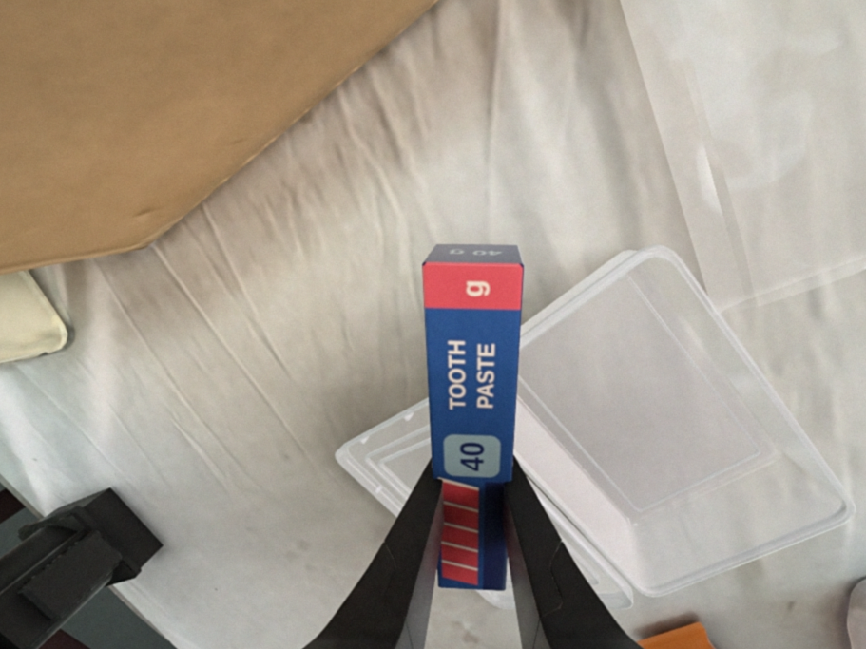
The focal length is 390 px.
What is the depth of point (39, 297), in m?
0.221
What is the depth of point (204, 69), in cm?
11.2
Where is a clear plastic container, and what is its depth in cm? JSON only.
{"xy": [631, 469], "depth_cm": 21.7}
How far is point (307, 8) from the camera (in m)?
0.110
